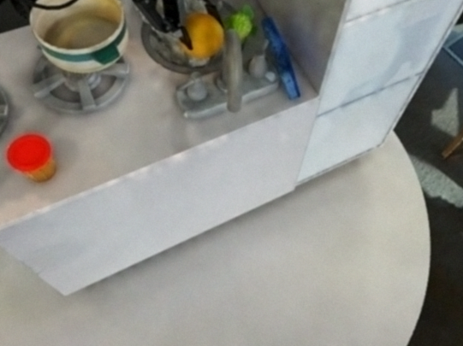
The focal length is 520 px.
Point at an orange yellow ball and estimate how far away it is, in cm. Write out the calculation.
Location: (200, 23)
Endpoints: (193, 57), (211, 15)
Span in the image = √((211 − 193)² + (57 − 15)²) = 46 px
Actual span ≈ 6.5 cm
Depth = focal length × actual span / span in the image = 520 × 6.5 / 46 = 73.5 cm
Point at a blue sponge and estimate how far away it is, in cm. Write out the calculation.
Location: (281, 47)
Endpoints: (266, 18), (297, 98)
Span in the image = √((297 − 266)² + (98 − 18)²) = 86 px
Actual span ≈ 13.0 cm
Depth = focal length × actual span / span in the image = 520 × 13.0 / 86 = 78.6 cm
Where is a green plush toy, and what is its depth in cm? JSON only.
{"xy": [239, 21], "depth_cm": 77.7}
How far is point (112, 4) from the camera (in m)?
0.756
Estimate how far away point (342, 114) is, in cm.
94.0
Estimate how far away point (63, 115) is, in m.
0.730
